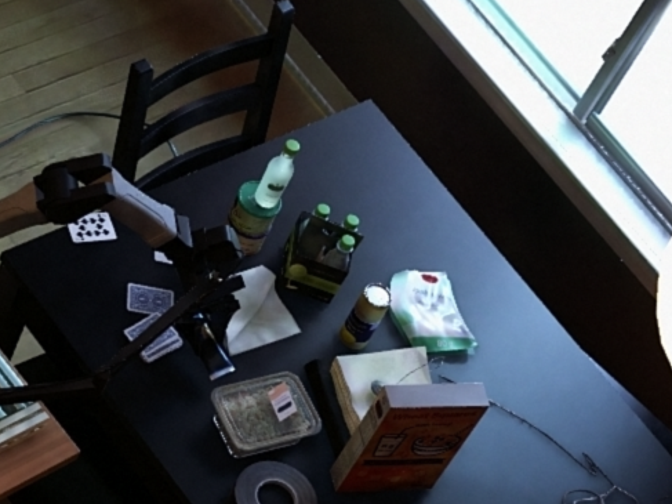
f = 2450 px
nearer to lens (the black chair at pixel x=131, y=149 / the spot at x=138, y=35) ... black chair at pixel x=131, y=149
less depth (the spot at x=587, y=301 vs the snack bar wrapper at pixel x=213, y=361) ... snack bar wrapper at pixel x=213, y=361
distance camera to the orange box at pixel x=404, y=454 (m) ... 4.39
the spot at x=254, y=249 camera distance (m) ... 4.70
